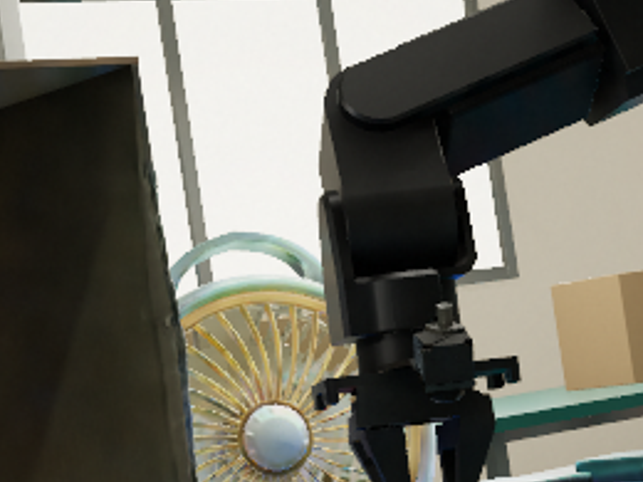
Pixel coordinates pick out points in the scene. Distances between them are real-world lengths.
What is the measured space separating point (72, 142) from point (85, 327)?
4.41 inches

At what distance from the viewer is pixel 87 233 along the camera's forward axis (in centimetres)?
139.0

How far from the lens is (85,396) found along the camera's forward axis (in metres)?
1.406

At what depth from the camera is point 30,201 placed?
1434 mm

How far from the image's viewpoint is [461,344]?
3.642 feet

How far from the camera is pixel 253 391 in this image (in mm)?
1433

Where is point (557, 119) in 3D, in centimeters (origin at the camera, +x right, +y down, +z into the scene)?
(13.1, -6.7, 128.9)

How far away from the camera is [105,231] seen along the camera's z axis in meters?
1.376

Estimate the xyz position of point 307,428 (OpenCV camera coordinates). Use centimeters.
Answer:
(-0.8, 11.7, 143.4)

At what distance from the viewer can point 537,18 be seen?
4.118 feet

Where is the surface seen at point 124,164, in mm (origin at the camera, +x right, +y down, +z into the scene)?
(-115, -45, 1356)

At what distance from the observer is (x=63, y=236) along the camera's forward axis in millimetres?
1410

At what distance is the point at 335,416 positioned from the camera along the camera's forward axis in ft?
4.725
